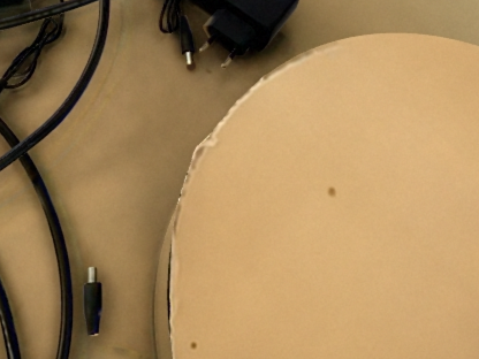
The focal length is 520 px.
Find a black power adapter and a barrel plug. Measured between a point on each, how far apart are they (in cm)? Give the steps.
Black power adapter: at (236, 25), depth ≈ 36.7 cm
Barrel plug: at (91, 317), depth ≈ 29.0 cm
Gap across the image ≈ 20.0 cm
Depth gap = 36.7 − 29.0 = 7.7 cm
Distance = √(gap across the image² + depth gap²) = √(20.0² + 7.7²) = 21.4 cm
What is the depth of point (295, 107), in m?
0.283
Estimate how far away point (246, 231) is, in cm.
25.1
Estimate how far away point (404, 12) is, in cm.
42.7
